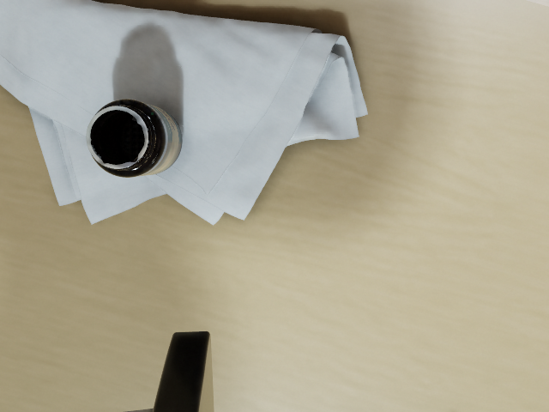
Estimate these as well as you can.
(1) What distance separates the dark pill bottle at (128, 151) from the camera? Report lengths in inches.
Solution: 20.7 inches.
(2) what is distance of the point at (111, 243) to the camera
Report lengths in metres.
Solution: 0.547 metres.
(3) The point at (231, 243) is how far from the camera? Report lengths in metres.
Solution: 0.543 metres.
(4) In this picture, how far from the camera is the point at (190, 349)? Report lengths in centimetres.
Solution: 14.6 centimetres.
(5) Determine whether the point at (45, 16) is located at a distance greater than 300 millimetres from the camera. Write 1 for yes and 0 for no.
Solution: 1
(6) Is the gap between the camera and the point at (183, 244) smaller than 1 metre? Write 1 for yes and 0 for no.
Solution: 1
